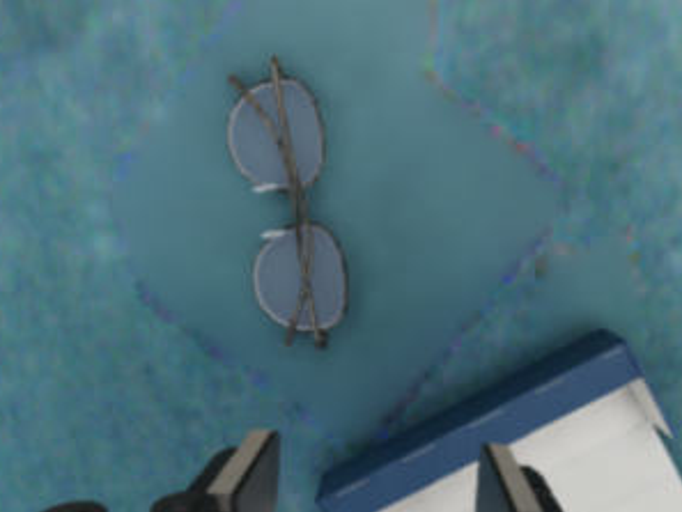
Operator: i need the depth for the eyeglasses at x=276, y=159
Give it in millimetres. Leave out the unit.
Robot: 267
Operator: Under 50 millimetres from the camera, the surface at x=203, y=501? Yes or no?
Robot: no
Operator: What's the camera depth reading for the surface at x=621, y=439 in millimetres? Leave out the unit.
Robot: 255
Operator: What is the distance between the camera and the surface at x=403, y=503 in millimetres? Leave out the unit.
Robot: 269
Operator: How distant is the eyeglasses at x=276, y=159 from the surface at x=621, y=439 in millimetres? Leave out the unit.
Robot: 212
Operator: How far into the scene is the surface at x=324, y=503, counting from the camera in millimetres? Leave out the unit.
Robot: 245
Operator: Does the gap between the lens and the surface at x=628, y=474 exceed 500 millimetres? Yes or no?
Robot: no
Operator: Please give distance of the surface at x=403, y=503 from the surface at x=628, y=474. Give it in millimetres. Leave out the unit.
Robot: 110
